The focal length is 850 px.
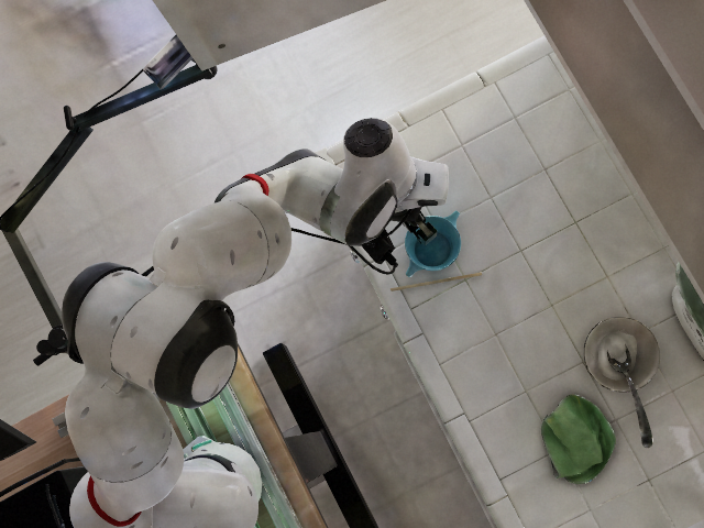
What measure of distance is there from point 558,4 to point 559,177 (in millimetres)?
513

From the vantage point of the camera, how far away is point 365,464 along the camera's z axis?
2.389 metres

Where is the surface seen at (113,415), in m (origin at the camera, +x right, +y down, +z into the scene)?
(-0.259, 0.164, 0.922)

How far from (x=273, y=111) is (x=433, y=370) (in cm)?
130.9

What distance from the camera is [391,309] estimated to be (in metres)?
1.529

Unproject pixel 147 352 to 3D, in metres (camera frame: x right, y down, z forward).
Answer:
(-0.216, 0.094, 0.898)

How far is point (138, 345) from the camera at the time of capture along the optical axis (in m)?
0.902

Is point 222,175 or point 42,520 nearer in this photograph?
point 42,520

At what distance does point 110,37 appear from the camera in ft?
8.734

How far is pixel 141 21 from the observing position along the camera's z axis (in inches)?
104.77

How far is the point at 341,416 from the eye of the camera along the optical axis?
2.416m

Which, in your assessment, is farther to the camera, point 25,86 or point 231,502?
point 25,86

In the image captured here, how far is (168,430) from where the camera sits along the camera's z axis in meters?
1.007

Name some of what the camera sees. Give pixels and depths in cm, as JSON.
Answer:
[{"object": "grey bowl", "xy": [642, 344], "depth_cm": 145.6}, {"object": "green cloth", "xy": [593, 443], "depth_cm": 144.2}, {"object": "metal utensil", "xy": [642, 419], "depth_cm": 138.5}]

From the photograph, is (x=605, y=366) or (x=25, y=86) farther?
(x=25, y=86)

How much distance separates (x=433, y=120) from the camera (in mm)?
1580

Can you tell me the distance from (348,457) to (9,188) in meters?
1.320

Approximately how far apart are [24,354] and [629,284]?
5.923ft
